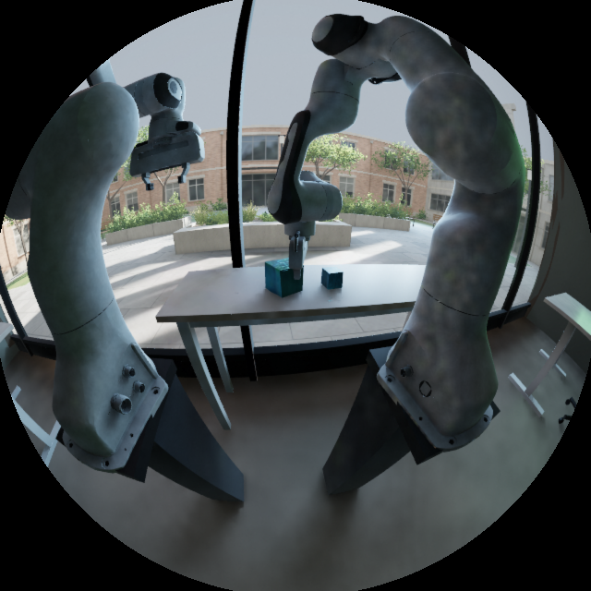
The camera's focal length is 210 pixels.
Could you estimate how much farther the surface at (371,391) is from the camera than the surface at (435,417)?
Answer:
about 6.0 in
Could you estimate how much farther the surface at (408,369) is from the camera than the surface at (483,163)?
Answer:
about 5.6 in
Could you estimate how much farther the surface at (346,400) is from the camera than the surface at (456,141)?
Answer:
about 38.8 in
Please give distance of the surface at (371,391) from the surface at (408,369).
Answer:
about 5.2 in
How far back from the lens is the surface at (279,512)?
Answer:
about 20.4 in
